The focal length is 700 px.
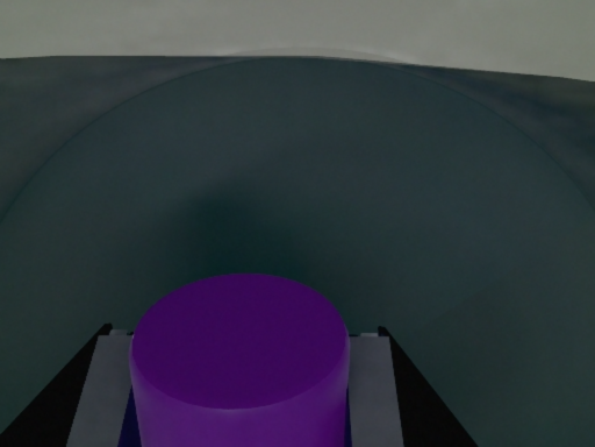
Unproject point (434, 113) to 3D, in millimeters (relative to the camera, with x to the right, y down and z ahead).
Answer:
(33, -26, 169)

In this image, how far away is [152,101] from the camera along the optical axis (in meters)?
0.169

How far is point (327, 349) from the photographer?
0.085 m

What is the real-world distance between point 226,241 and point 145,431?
93mm

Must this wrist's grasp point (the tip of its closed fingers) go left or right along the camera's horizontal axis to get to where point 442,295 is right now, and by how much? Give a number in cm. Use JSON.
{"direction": "right", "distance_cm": 4.5}

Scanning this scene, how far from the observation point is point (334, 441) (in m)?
0.088

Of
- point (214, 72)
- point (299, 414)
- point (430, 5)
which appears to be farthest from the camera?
point (214, 72)

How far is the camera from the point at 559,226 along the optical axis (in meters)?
0.175

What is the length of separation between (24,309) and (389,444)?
130 millimetres

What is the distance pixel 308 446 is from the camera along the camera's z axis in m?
0.083

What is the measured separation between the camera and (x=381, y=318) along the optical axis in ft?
0.597

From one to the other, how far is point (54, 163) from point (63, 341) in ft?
0.155

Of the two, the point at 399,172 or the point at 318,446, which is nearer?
the point at 318,446

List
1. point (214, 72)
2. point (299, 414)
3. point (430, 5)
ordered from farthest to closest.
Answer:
1. point (214, 72)
2. point (299, 414)
3. point (430, 5)

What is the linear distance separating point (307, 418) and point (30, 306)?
12.3cm

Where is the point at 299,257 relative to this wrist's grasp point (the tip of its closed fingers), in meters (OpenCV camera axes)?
(0.008, -0.017, 0.075)

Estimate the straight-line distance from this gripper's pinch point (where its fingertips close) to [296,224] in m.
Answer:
0.078

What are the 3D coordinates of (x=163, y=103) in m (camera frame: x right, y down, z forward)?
(-0.032, -0.029, 0.169)

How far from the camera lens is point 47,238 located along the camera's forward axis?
0.583ft

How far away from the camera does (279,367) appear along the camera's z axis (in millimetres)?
82

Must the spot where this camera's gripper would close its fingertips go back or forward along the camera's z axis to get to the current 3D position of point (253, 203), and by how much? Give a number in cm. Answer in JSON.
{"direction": "forward", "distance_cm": 7.2}

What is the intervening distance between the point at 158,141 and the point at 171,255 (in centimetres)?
2.9

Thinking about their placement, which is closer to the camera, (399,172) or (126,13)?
(126,13)

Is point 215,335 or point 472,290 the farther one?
point 472,290

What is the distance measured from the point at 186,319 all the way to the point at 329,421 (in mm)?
22

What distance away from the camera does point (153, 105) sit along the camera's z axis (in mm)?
169

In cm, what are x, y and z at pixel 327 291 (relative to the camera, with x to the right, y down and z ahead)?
(0.8, 1.8, 18.0)
